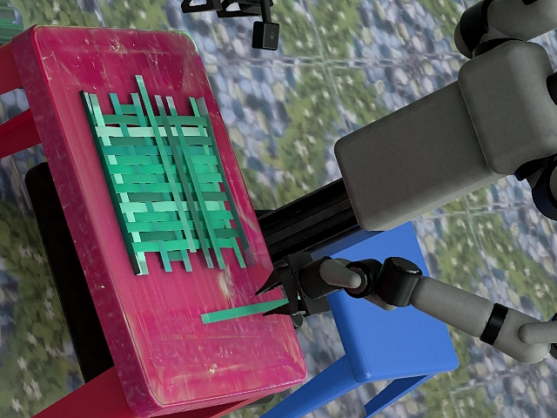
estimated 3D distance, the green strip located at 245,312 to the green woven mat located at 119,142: 1.1 feet.
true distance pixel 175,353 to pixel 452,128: 2.1 feet.
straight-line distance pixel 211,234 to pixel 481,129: 1.5 feet.
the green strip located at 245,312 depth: 11.3 feet.
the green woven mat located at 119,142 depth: 11.0 feet.
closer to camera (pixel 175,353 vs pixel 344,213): Pixel 175,353.
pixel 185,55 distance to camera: 11.8 feet.
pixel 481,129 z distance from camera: 11.4 feet.
